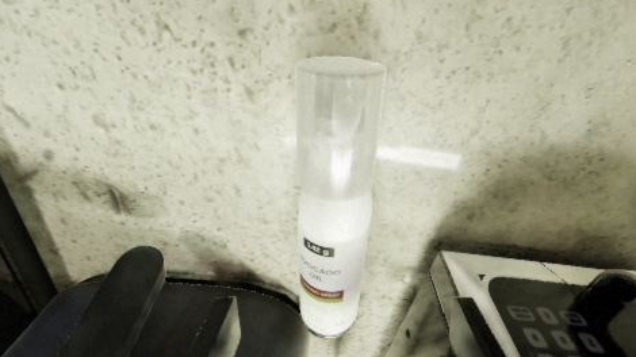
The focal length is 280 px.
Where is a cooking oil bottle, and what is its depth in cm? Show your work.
Position in the image: (337, 215)
Edges: (299, 198), (372, 198)
Apparent size = 372 - 299 = 73 px
True size ~ 4.8 cm
Distance from the camera = focal length * true size / apparent size = 280 * 4.8 / 73 = 18.4 cm
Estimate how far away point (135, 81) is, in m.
0.188
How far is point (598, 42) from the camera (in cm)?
17.8
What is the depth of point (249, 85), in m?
0.190
